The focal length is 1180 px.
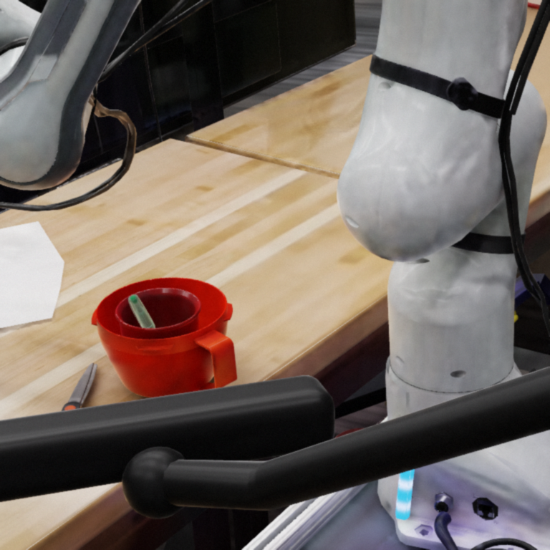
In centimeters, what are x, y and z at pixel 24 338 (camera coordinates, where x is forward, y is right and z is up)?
(134.5, -28.4, -7.2)

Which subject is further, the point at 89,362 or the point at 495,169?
the point at 89,362

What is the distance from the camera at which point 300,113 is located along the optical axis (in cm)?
198.8

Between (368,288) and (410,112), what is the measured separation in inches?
21.65

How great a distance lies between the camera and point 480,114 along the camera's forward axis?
883 millimetres

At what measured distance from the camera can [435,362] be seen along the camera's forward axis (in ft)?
3.296

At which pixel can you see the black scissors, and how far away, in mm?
[82,386], 1228 mm

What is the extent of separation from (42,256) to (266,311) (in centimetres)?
33.7

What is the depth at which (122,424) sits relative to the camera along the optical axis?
52.1 centimetres

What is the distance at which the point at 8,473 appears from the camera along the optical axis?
0.507m

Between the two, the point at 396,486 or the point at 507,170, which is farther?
the point at 396,486

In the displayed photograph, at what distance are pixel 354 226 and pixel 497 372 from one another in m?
0.212

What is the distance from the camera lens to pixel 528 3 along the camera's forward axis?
251.2 cm

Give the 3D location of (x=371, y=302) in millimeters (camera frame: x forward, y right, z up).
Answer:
(1379, 112, -32)

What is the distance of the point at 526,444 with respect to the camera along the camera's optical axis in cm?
102.3

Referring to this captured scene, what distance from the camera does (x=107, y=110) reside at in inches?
43.54

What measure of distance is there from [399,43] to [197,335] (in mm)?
406
